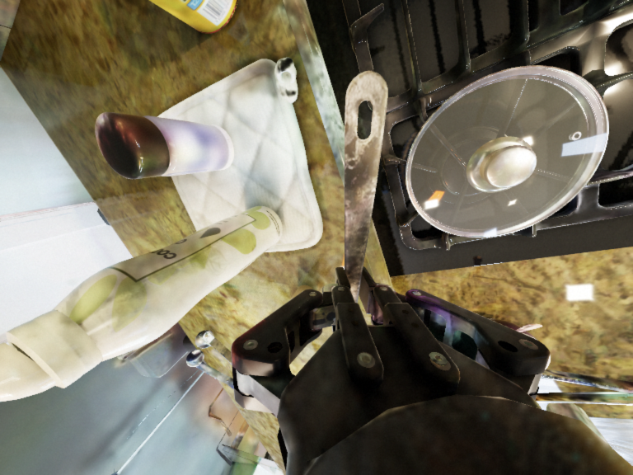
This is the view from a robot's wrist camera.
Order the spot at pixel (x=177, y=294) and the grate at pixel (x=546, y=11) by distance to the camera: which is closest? The spot at pixel (x=177, y=294)
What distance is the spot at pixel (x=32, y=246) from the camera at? 39.2 inches
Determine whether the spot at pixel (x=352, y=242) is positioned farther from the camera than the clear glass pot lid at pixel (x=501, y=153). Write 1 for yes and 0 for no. 0
